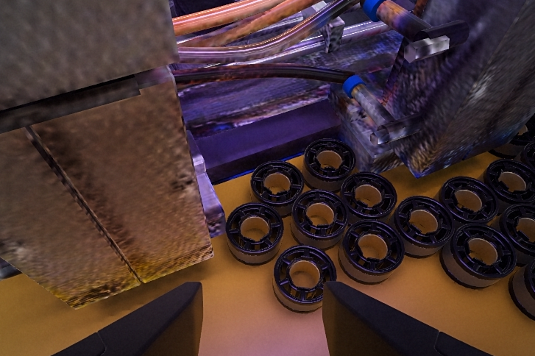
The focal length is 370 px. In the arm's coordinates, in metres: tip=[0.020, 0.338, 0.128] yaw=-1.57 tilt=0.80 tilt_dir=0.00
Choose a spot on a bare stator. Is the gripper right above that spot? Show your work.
Bare stator: at (455, 254)
Where the gripper would land: (259, 349)
Offset right in the picture ≈ 0.083 m
Offset up in the picture ≈ 0.035 m
Picture right, in the arm's axes = (cos(yaw), sin(yaw)) = (cos(-1.57), sin(-1.57)) = (0.001, -1.000)
Picture up, in the arm's axes = (-sin(yaw), cos(yaw)) = (1.000, 0.001)
Move = offset right · picture right + offset up · picture up = 0.083 · (0.001, -1.000) + 0.035 · (1.000, 0.001) = (0.035, -0.083) m
Target = tip + move = (0.020, 0.338) + (0.035, -0.083) = (0.055, 0.255) m
Distance to move = √(0.035² + (-0.083)²) = 0.090 m
Lined up (within 0.02 m)? 0.090 ≥ 0.02, so no
